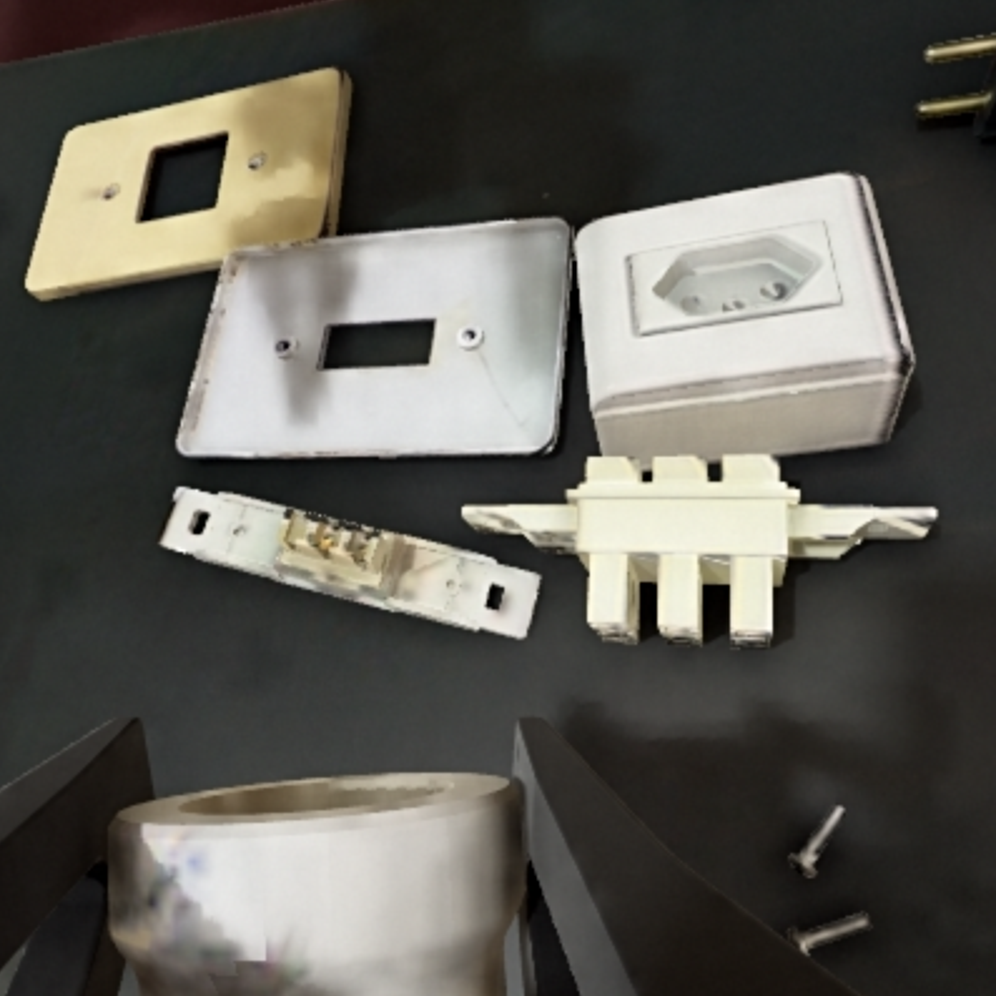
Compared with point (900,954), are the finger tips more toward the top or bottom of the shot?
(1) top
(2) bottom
1
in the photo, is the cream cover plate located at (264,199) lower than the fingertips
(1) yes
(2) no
2
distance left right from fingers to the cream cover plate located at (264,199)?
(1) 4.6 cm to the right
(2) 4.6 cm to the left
2
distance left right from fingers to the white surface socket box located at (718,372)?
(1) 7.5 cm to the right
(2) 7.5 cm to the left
1
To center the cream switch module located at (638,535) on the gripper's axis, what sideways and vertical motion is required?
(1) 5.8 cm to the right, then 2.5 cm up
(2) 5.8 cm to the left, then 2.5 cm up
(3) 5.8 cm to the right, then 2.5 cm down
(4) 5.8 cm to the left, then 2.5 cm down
3
